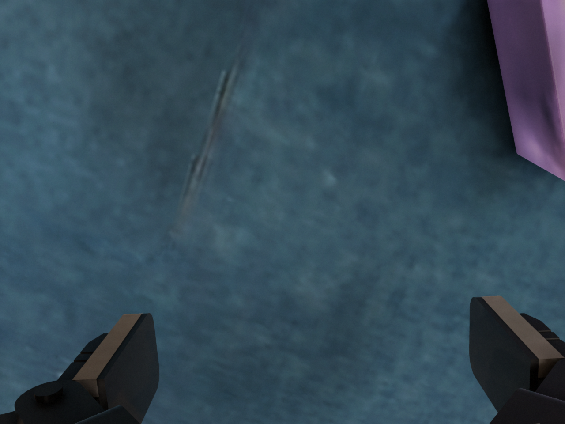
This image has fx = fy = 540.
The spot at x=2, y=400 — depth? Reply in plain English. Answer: I'd estimate 25 centimetres.
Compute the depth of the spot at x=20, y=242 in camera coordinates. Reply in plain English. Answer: I'd say 23 centimetres.
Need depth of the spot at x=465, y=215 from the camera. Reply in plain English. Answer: Maybe 22 centimetres.
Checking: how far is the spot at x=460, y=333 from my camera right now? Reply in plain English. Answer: About 24 centimetres.
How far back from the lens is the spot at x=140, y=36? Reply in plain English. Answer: Around 20 centimetres.
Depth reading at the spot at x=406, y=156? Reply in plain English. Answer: Depth: 21 centimetres.
